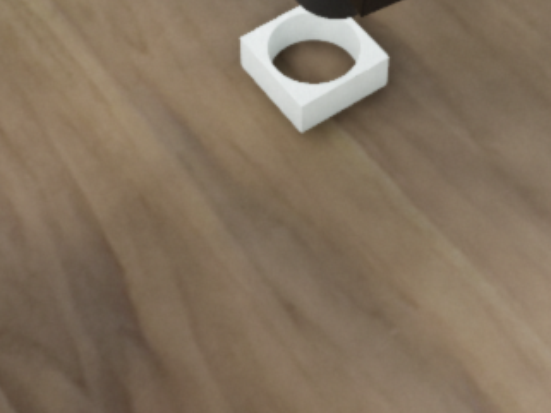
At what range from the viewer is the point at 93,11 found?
25.84 inches

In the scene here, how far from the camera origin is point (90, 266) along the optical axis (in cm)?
57.9

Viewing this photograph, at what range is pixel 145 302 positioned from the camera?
0.569 m

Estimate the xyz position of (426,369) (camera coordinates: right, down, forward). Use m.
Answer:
(0.059, 0.064, 0.551)

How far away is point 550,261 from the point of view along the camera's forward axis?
577 mm

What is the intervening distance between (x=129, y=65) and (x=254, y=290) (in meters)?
0.132

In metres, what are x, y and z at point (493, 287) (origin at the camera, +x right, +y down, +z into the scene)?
(0.089, 0.033, 0.571)

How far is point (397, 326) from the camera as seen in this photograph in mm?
562

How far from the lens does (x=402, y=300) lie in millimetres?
568

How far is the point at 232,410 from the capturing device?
542mm

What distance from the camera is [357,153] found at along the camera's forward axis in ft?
1.997

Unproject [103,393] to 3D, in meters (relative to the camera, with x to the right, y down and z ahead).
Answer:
(-0.067, 0.073, 0.547)

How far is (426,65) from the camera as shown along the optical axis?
635mm
